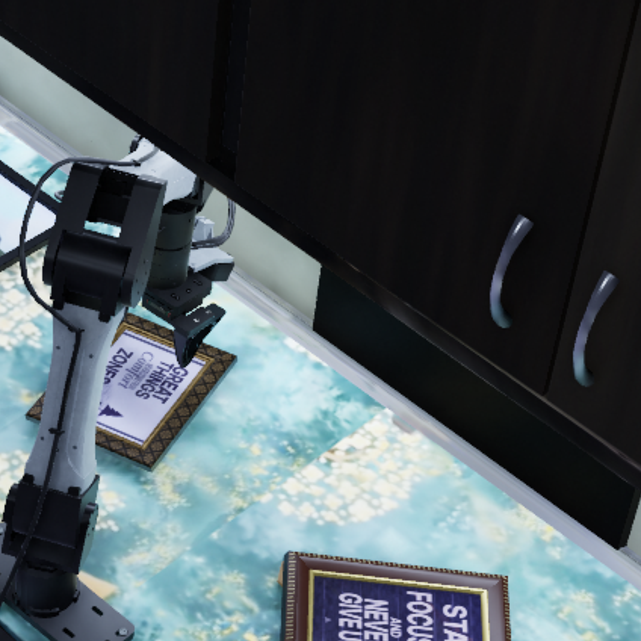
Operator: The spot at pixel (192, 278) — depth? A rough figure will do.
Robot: 8 feet from the camera.
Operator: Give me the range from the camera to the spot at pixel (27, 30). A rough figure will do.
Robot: I'd say 6 feet.
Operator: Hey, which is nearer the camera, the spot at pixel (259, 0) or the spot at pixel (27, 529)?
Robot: The spot at pixel (259, 0) is closest.
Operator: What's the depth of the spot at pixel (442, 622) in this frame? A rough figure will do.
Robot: About 7 feet.
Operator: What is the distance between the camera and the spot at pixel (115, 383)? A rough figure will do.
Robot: That's 8 feet.
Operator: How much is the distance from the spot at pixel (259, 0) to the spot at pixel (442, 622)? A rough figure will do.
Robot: approx 3 feet
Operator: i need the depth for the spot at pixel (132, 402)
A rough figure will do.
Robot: It's roughly 8 feet from the lens.
